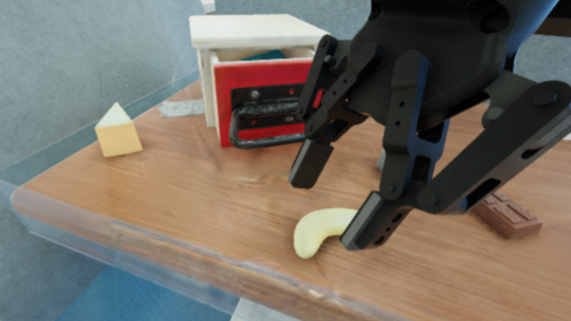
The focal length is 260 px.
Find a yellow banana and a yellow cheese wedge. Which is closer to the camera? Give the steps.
Yellow banana: pixel (313, 237), depth ≈ 16.8 cm
Yellow cheese wedge: pixel (118, 133), depth ≈ 25.1 cm
Depths: 16.8 < 25.1
Closer to the camera: yellow banana
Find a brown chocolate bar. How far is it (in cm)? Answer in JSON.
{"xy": [494, 213], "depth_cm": 19.8}
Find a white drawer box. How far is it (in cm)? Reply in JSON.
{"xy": [276, 33], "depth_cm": 27.0}
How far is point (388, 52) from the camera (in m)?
0.134
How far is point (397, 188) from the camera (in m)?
0.121
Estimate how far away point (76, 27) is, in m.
0.350
